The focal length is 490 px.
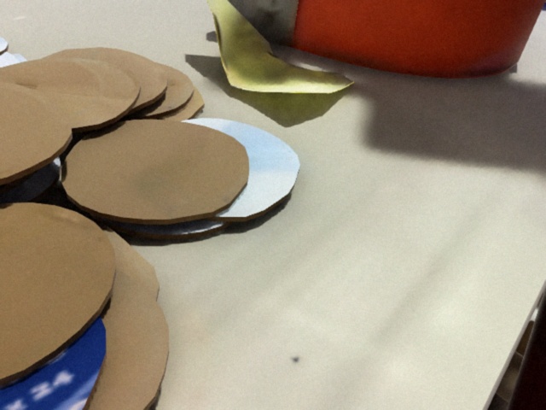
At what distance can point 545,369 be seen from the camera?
10.81 inches

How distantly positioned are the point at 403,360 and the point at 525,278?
53 mm

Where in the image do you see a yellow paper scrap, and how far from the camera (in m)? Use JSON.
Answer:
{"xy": [234, 39], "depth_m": 0.224}

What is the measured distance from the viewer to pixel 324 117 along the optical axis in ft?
0.68

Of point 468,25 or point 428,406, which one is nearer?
point 428,406

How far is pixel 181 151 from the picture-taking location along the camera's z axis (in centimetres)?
16.2

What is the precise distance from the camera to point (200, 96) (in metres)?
0.20

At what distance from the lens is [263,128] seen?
196 millimetres

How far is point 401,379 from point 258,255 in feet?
0.16

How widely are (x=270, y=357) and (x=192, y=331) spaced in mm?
19

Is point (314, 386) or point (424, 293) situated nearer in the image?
point (314, 386)

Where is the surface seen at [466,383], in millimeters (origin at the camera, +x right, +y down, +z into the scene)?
(45, 41, 115)

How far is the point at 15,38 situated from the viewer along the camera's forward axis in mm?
236

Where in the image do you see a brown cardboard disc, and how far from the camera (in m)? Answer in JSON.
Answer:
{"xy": [136, 151], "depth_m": 0.160}

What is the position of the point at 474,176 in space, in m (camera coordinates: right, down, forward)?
(0.076, -0.011, 0.185)

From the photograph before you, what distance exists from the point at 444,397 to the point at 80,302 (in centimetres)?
8.3

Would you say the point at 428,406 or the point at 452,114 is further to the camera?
the point at 452,114

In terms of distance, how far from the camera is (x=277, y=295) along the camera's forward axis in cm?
13.0

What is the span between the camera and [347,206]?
163 millimetres
